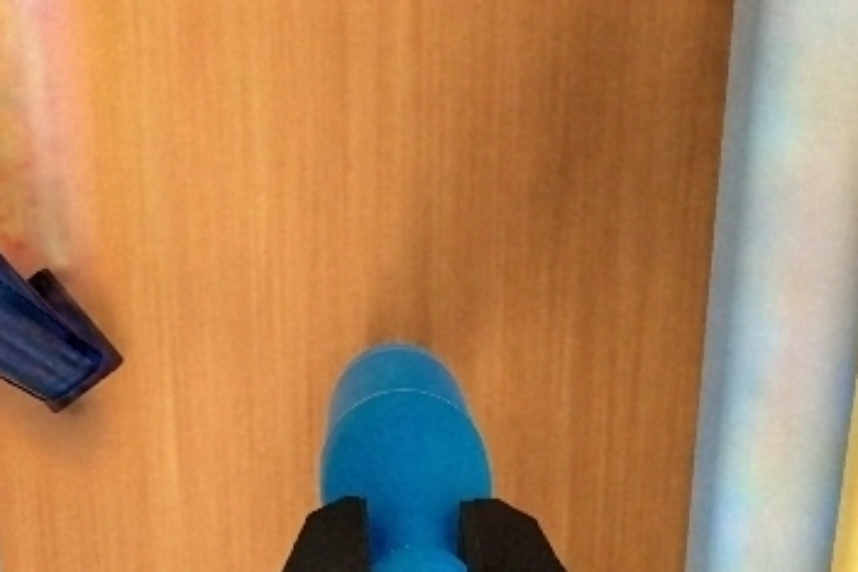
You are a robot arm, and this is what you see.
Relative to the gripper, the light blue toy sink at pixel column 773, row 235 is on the right.
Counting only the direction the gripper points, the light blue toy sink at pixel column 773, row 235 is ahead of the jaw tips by 2.6 centimeters.
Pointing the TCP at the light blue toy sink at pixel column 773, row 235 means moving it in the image up.
